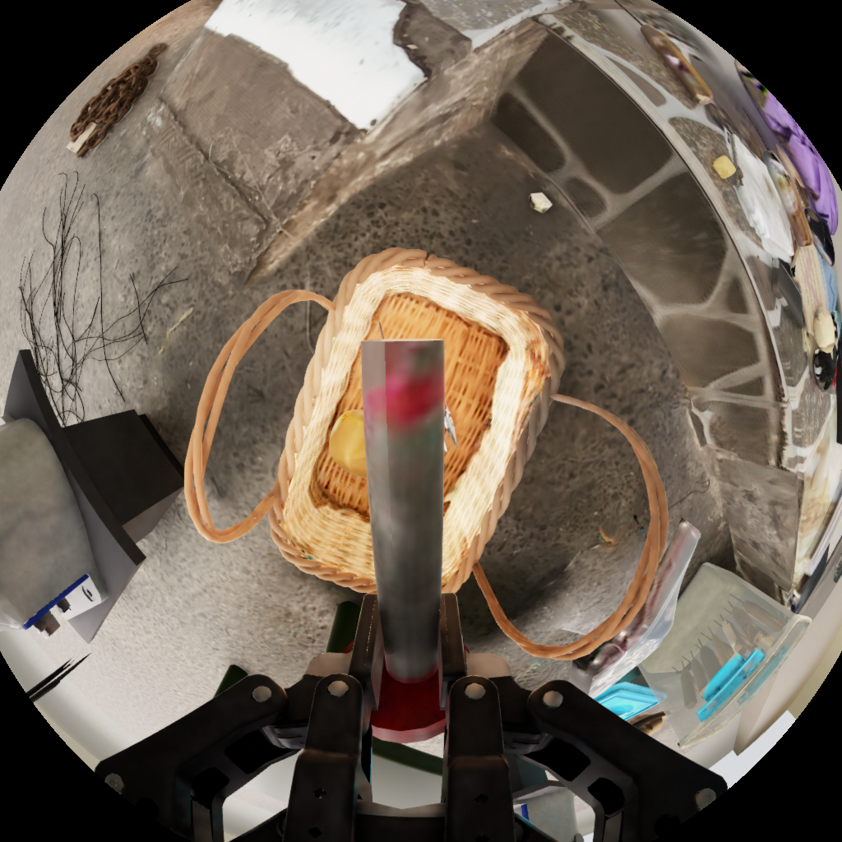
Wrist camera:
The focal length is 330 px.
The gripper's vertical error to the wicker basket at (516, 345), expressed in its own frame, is 0.098 m up.
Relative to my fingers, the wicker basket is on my right.
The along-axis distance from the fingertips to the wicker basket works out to 0.180 m.
